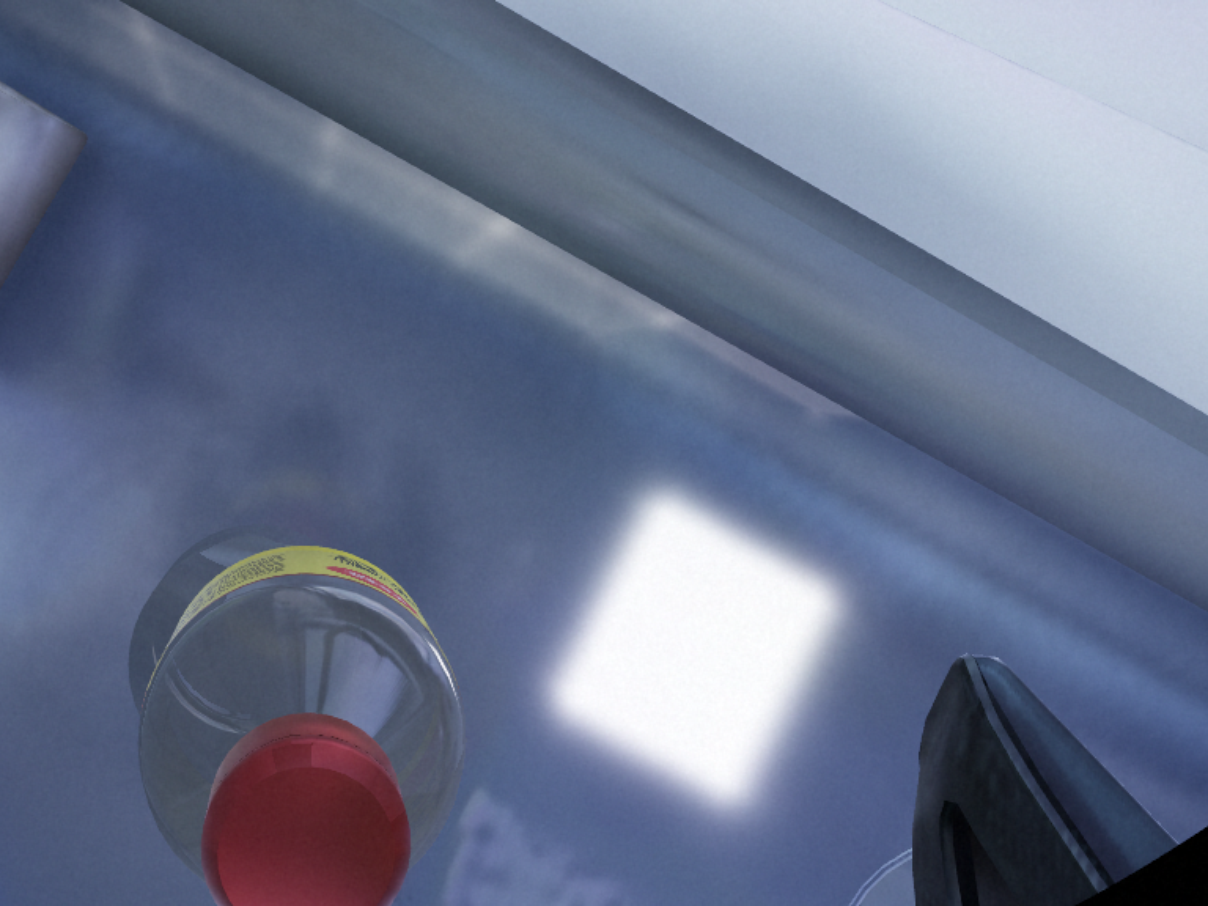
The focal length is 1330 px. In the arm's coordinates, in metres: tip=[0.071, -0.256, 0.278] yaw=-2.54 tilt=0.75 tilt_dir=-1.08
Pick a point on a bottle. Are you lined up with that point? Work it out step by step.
Bottle: at (249, 637)
Spot straight below the gripper: (333, 494)
Gap right in the picture ~ -0.018 m
Gap up in the picture ~ -0.012 m
Picture right, in the arm's axes = (cos(yaw), sin(yaw)) = (cos(-2.54), sin(-2.54)) = (-0.824, -0.566)
Picture up, in the arm's axes = (-sin(yaw), cos(yaw)) = (0.566, -0.824)
Move = gap right * picture right + gap up * picture up = -0.018 * (-0.824, -0.566) + (-0.012) * (0.566, -0.824) = (0.008, 0.020) m
Target = tip + move = (0.071, -0.256) + (0.008, 0.020) = (0.079, -0.236) m
Distance to move = sqrt(0.008**2 + 0.020**2) = 0.022 m
Lined up (within 0.02 m)? 0.022 >= 0.02, so no
